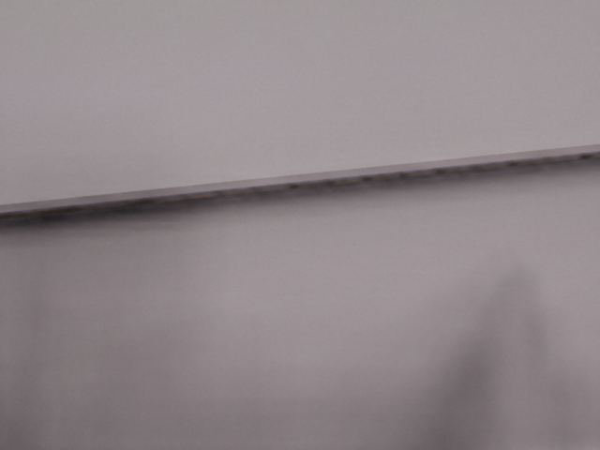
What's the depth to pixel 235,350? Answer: 10.0 centimeters.
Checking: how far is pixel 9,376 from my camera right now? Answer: 9.8 centimeters.
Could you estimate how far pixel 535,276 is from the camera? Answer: 10.4 centimeters.
